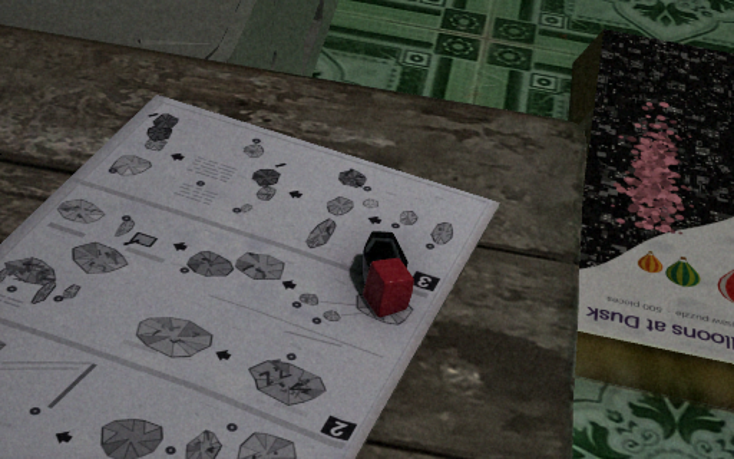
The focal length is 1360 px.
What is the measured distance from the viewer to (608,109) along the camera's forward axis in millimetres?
1003

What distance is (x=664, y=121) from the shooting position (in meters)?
0.999

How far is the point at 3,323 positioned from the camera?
39.8cm

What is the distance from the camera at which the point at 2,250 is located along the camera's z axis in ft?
1.387

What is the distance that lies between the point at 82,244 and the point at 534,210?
155mm

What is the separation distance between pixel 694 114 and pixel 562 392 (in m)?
0.649

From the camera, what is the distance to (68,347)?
393 millimetres

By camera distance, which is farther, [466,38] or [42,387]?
[466,38]

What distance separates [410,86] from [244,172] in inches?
24.20

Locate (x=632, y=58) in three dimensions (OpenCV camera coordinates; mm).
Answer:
(209, -134, 1066)

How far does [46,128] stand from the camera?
0.480 metres

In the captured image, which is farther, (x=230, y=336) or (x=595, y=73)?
(x=595, y=73)

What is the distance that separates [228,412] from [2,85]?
0.604ft

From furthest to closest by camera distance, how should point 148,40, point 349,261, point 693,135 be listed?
point 693,135
point 148,40
point 349,261

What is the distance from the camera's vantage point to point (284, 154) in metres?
0.479

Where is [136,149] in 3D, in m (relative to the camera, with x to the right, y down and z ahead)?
(-0.080, -0.028, 0.472)

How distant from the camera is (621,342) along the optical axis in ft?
2.644

